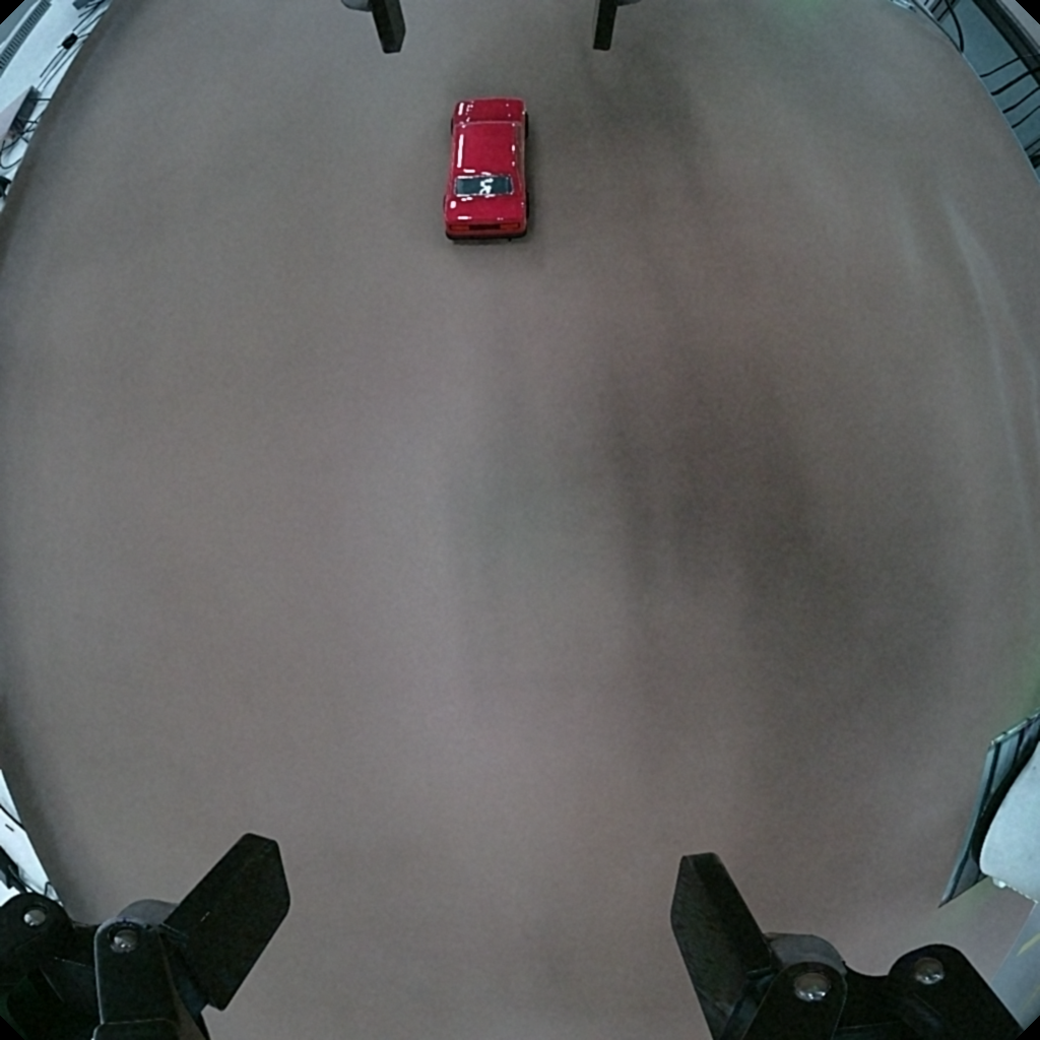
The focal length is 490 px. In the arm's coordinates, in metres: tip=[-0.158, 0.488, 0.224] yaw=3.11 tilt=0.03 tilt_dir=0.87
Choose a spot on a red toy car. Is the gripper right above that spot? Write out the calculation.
Red toy car: pixel (497, 124)
Where the gripper would land: (509, 671)
Offset right in the picture ≈ -0.007 m
Offset up in the picture ≈ 0.296 m
Picture right, in the arm's axes = (cos(yaw), sin(yaw)) = (cos(3.11), sin(3.11)) = (-1.000, 0.032)
Picture up, in the arm's axes = (-sin(yaw), cos(yaw)) = (-0.032, -1.000)
Move = offset right × picture right + offset up × picture up = -0.007 × (-1.000, 0.032) + 0.296 × (-0.032, -1.000) = (-0.002, -0.296) m
Goal = tip + move = (-0.158, 0.488) + (-0.002, -0.296) = (-0.160, 0.192) m
Distance to move = √((-0.002)² + (-0.296)²) = 0.296 m
Lined up (within 0.02 m)? 0.296 ≥ 0.02, so no
